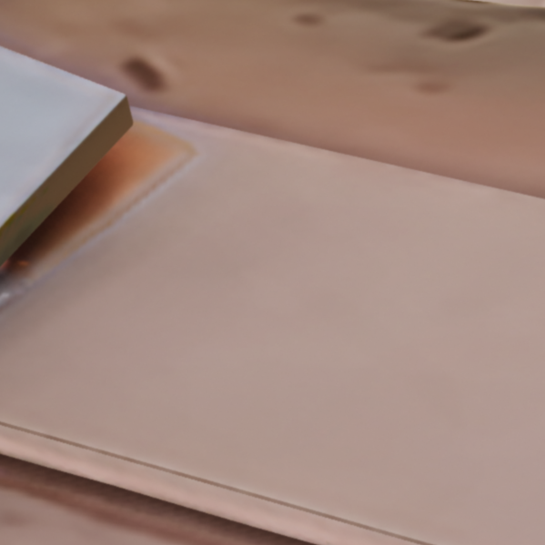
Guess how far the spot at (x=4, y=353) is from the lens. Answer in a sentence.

From the look of it, the spot at (x=4, y=353) is 32.4 cm from the camera.

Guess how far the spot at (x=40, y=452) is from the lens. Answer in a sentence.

From the look of it, the spot at (x=40, y=452) is 31.5 cm from the camera.

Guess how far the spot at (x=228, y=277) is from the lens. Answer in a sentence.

From the look of it, the spot at (x=228, y=277) is 33.6 cm from the camera.

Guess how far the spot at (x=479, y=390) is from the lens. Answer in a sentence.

From the look of it, the spot at (x=479, y=390) is 31.6 cm from the camera.

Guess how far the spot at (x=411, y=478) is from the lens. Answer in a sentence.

From the look of it, the spot at (x=411, y=478) is 30.3 cm from the camera.

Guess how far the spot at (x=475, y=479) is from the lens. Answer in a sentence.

From the look of it, the spot at (x=475, y=479) is 30.2 cm from the camera.

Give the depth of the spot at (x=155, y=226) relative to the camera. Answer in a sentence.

Along the camera's viewing axis, the spot at (x=155, y=226) is 34.6 cm out.

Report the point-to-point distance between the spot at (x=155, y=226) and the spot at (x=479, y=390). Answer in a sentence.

As the crow flies, the spot at (x=155, y=226) to the spot at (x=479, y=390) is 6.7 cm.

